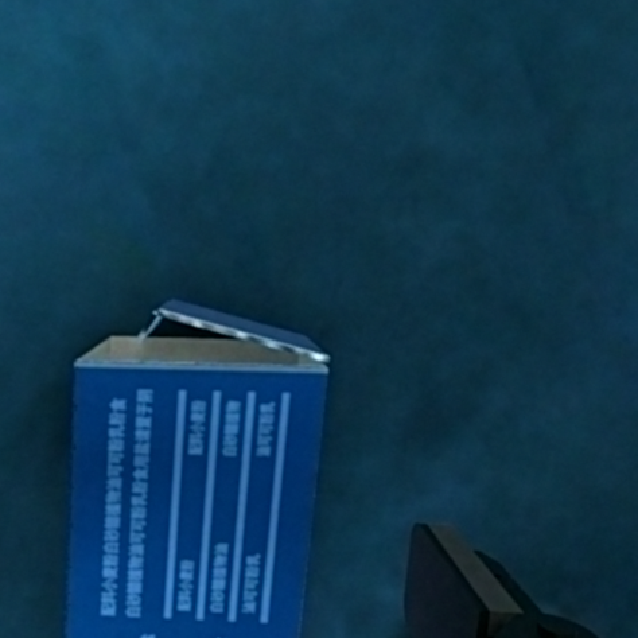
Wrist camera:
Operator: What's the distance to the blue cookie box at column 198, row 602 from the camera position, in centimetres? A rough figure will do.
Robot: 14 centimetres
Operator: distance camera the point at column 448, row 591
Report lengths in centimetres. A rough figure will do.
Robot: 12 centimetres
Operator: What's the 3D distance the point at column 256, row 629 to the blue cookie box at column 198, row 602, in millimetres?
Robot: 14 millimetres
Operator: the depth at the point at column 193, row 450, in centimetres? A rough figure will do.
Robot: 14 centimetres
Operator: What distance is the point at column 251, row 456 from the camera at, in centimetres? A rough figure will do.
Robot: 14 centimetres
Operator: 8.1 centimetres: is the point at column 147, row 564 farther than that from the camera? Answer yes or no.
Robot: Yes
